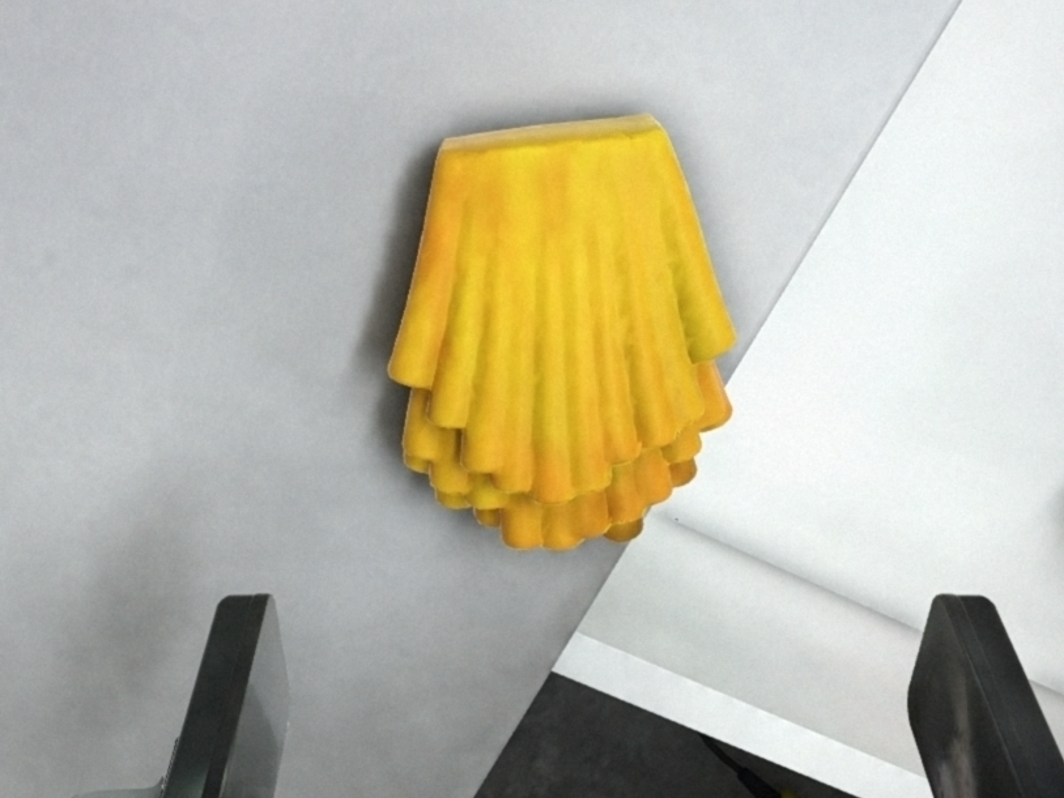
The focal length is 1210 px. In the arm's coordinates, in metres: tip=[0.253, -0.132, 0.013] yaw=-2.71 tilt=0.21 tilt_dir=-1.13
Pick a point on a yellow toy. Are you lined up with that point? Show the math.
Yellow toy: pixel (601, 259)
Where the gripper would land: (589, 495)
Gap right in the picture ≈ 0.001 m
Gap up in the picture ≈ 0.036 m
Picture right, in the arm's axes = (cos(yaw), sin(yaw)) = (cos(-2.71), sin(-2.71)) = (-0.908, -0.418)
Picture up, in the arm's axes = (-sin(yaw), cos(yaw)) = (0.418, -0.908)
Move = gap right · picture right + gap up · picture up = 0.001 · (-0.908, -0.418) + 0.036 · (0.418, -0.908) = (0.014, -0.033) m
Goal = tip + move = (0.253, -0.132) + (0.014, -0.033) = (0.267, -0.165) m
Distance to move = √(0.014² + (-0.033)²) = 0.036 m
Lined up (within 0.02 m)? 0.036 ≥ 0.02, so no
